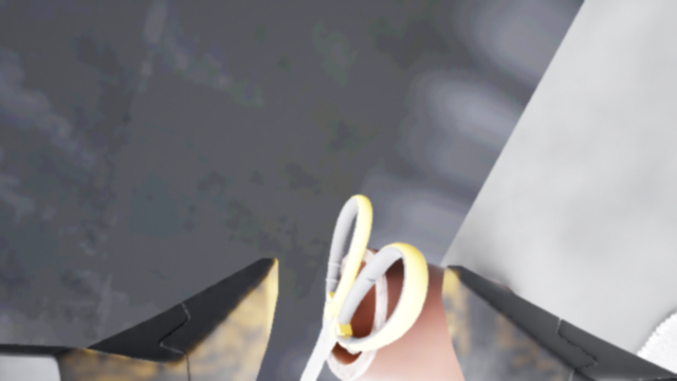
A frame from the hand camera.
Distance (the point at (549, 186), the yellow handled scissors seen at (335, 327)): 18 centimeters
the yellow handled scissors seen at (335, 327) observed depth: 24 centimeters
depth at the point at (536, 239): 27 centimeters
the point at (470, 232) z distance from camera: 34 centimeters
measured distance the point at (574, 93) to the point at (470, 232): 13 centimeters
